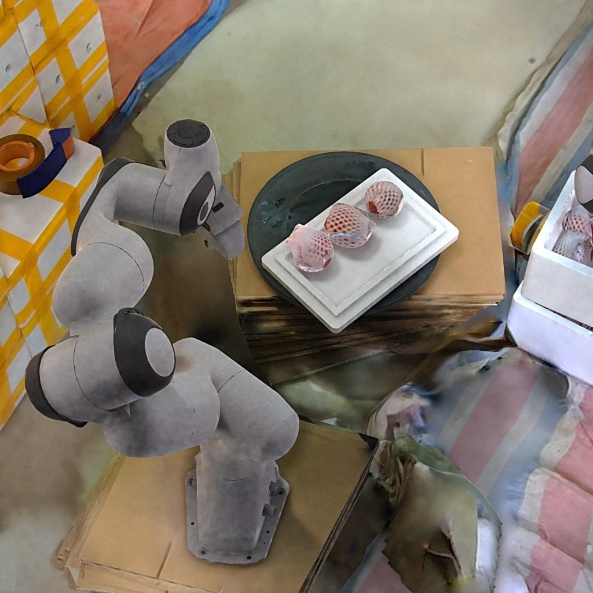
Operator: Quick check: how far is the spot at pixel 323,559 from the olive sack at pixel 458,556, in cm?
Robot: It comes to 24 centimetres.
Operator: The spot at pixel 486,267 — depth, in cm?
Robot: The camera is 251 centimetres from the spot at pixel 486,267.
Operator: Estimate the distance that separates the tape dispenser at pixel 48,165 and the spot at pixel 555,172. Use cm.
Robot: They're about 113 centimetres apart.
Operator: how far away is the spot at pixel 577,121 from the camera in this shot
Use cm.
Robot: Looks like 292 centimetres.
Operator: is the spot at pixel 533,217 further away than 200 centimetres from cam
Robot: Yes
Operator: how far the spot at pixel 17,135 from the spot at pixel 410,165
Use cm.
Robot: Just about 80 centimetres.
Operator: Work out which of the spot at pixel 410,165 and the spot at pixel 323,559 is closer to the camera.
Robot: The closer one is the spot at pixel 323,559.
